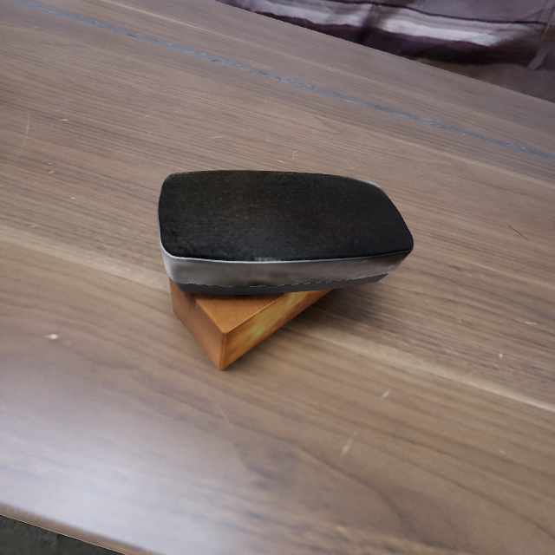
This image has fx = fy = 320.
(1) Which is the more distant of the spot at 225,178 and the spot at 192,167?
Solution: Looks like the spot at 192,167.
(2) How far back from the lens is the black whiteboard eraser at pixel 341,239 in centimeters?
Solution: 14cm.
(3) Quick check: how far is the spot at 192,167 from the orange brown block at pixel 233,314 in centimeters?
Solution: Estimated: 17cm.
(4) How far apart, point to point, are the spot at 189,353 and the black whiteboard eraser at pixel 341,239 in centimeters?
Solution: It comes to 9cm.
(5) Please compute the straight-line distance between the spot at 454,300 and the spot at 225,178. (Unit: centimeters)
Solution: Approximately 18cm.
(6) I'm checking: the orange brown block at pixel 233,314 further than 20cm from the camera? Write 1 for yes and 0 for no.
Solution: 0
(7) Range to the spot at 427,183 in centimeters?
Solution: 32cm from the camera.
